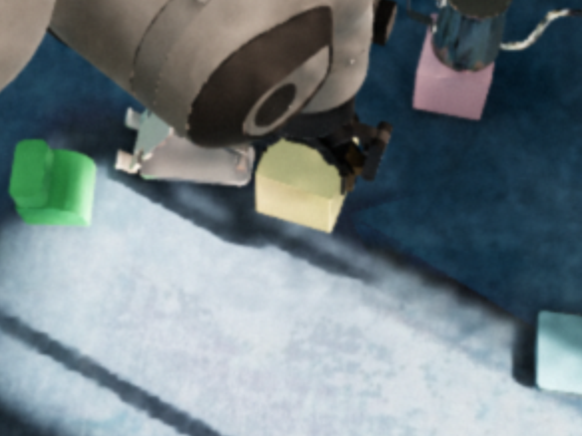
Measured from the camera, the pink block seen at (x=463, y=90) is 88 centimetres away.
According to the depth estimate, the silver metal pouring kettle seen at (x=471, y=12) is 80 centimetres from the camera.
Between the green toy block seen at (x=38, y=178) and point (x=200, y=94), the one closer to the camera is point (x=200, y=94).
